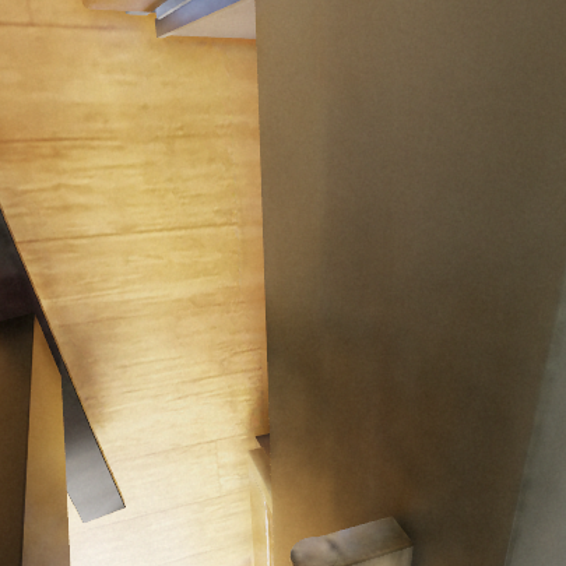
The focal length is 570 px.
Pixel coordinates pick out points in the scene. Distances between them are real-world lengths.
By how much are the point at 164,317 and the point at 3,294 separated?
0.275 meters

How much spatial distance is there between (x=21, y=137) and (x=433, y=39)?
820 mm

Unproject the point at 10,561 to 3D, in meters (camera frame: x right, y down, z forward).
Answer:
(-0.168, 0.171, 0.334)

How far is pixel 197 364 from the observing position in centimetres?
100.8

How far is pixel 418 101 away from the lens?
123 millimetres

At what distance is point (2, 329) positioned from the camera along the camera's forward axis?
0.719 metres

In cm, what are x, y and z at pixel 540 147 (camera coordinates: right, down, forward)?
(4.0, -2.1, 9.2)

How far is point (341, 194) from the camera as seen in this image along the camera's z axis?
0.163 metres

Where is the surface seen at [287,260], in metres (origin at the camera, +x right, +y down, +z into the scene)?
(0.002, -0.007, 0.214)

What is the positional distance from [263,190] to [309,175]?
0.165ft

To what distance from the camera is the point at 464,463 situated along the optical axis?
4.59 inches

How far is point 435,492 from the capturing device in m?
0.129

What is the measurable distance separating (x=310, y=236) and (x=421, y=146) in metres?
0.070

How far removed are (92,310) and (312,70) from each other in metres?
0.817

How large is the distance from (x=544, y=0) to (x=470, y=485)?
88 millimetres

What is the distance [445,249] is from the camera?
11.8cm

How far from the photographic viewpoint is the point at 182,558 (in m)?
1.118

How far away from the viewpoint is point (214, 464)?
108.0 cm
